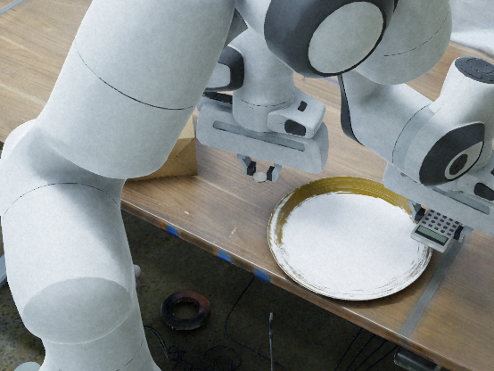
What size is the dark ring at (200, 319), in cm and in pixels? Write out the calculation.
Actual size ≈ 13.9 cm
Edges: (160, 310), (211, 310)
Size in pixels = 211 - 160 = 51 px
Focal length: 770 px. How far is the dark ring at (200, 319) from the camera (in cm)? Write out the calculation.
Distance = focal length * actual size / size in pixels = 770 * 13.9 / 51 = 209.9 cm
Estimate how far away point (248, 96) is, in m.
1.055
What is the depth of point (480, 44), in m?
1.593
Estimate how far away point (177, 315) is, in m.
2.153
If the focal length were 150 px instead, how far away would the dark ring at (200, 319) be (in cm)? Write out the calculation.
Distance = focal length * actual size / size in pixels = 150 * 13.9 / 51 = 40.9 cm
